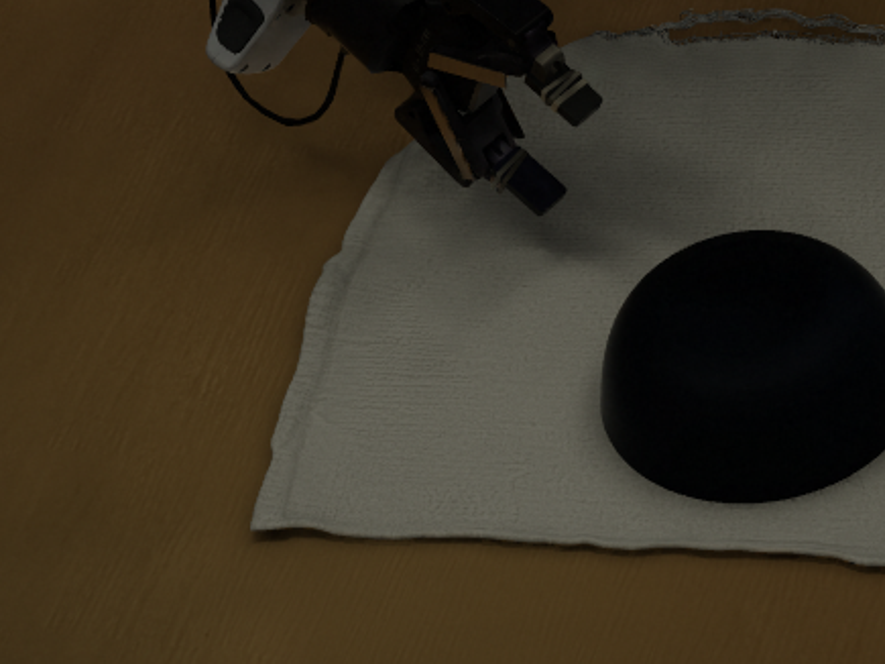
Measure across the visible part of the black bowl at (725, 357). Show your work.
Physical span ≈ 15.2 cm
Opposite edges: (759, 230), (759, 503)
Apparent span = 503 − 230 = 273 px
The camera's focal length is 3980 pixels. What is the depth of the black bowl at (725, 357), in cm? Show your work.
Distance = focal length × physical span / apparent span = 3980 × 15.2 / 273 = 221.6 cm
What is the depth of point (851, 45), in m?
2.337
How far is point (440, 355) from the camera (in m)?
2.192
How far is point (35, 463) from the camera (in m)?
2.181
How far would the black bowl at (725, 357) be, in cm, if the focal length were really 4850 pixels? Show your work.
Distance = focal length × physical span / apparent span = 4850 × 15.2 / 273 = 270.0 cm
